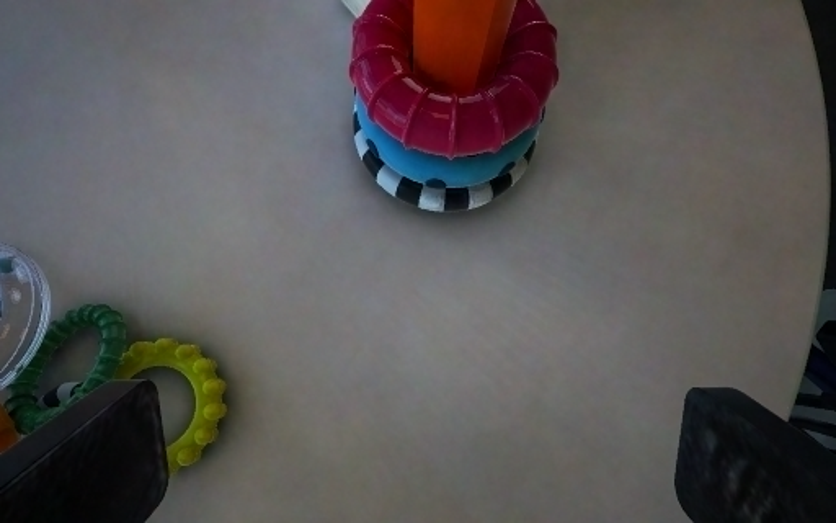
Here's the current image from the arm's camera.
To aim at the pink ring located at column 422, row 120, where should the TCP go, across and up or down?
0.0 inches right, 2.6 inches up.
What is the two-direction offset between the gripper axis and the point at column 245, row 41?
4.3 inches left, 5.0 inches up.
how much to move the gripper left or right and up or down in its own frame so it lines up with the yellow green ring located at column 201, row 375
4.3 inches left, 2.1 inches down.
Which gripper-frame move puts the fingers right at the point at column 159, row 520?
5.0 inches left, 4.8 inches down, 3.8 inches forward.
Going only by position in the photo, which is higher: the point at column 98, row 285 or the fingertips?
The point at column 98, row 285.
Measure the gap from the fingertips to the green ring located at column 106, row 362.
7.1 inches.
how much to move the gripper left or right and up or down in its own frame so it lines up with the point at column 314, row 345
2.2 inches left, 1.8 inches down.
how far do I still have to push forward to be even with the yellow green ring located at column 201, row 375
4.6 inches.
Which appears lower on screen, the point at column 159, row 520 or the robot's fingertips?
The point at column 159, row 520.
